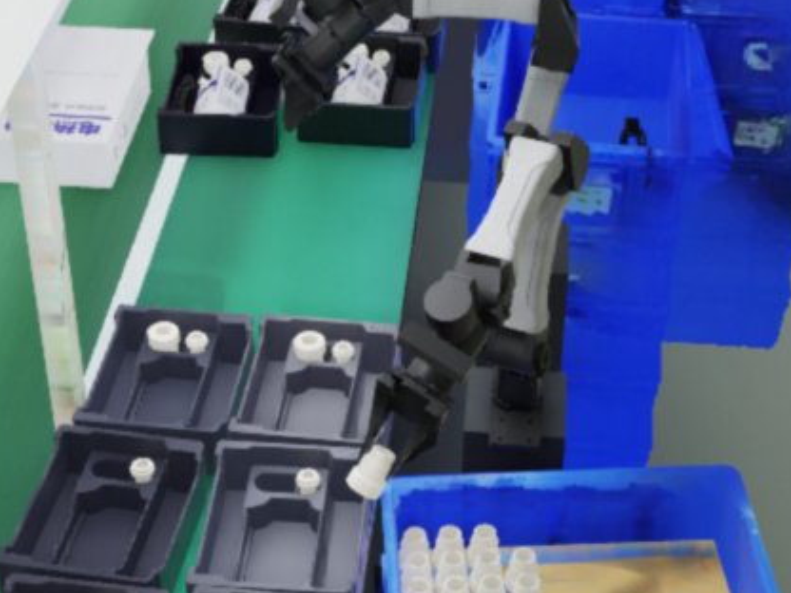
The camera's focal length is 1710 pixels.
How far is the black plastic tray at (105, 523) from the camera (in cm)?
215.0
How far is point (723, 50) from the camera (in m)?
3.27
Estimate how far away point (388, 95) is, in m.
3.02
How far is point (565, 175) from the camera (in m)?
2.21
